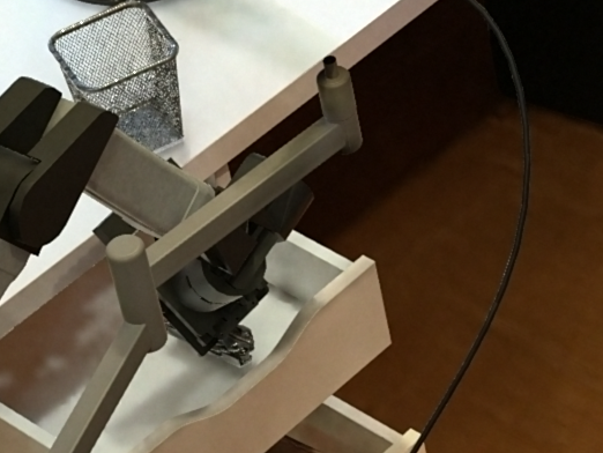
Given point (317, 351) and point (593, 245), the farther one from the lens is point (593, 245).
Between point (312, 6) and point (433, 269), the lens is nearest to point (312, 6).
The vector from the gray pen holder near (140, 118) to point (312, 6) has a length of 0.25 m.
The picture puts the gray pen holder near (140, 118) at a depth of 3.17 m.
From the viewpoint of this photo, point (395, 443) is 3.25 m away.
